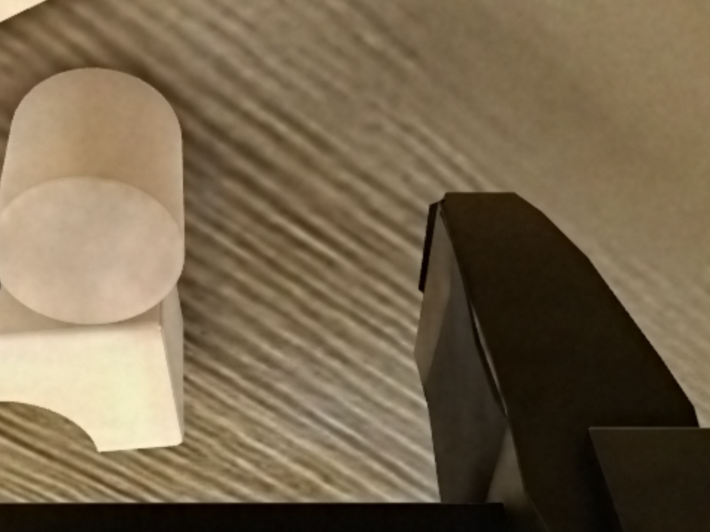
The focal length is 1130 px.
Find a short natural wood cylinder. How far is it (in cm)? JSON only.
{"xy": [119, 192], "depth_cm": 16.0}
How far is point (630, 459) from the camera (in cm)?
9.2
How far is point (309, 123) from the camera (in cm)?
19.0
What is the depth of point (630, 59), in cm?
18.3
